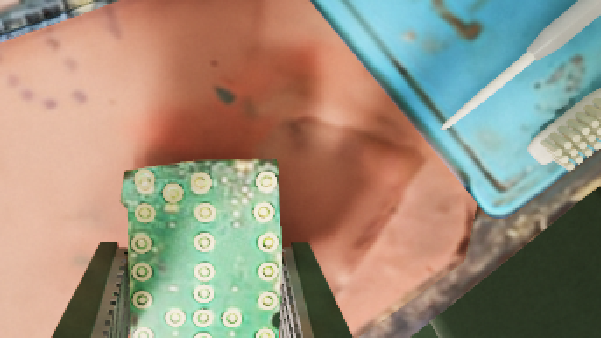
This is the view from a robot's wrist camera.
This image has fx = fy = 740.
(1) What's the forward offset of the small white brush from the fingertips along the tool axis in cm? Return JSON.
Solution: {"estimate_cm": 1.5}
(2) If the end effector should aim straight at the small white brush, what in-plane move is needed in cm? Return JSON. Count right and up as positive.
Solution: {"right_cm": 10.1, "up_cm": 4.3}
